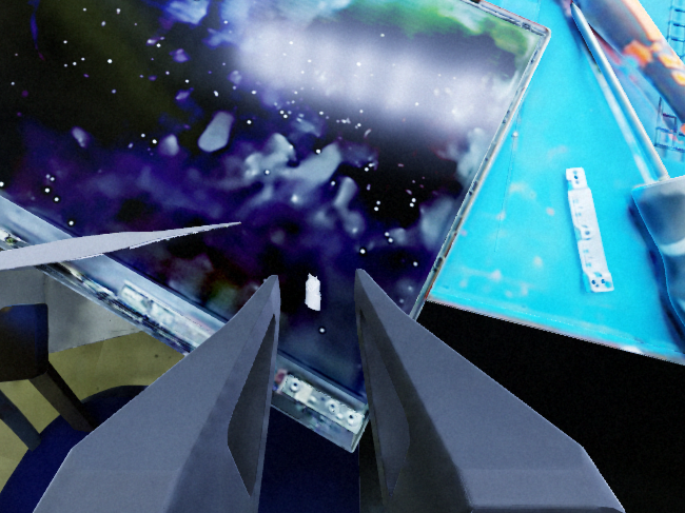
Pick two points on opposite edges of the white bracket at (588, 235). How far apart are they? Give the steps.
Actual size ≈ 5.8 cm
Opposite edges: (575, 167), (600, 291)
Size in pixels = √((600 − 575)² + (291 − 167)²) = 126 px
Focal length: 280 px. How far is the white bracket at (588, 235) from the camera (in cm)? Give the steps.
Depth = focal length × actual size / size in pixels = 280 × 5.8 / 126 = 12.9 cm
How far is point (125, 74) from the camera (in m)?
0.14
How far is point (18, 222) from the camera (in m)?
0.13
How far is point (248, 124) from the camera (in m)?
0.14
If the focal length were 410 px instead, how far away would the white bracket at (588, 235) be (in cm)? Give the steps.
Depth = focal length × actual size / size in pixels = 410 × 5.8 / 126 = 18.9 cm
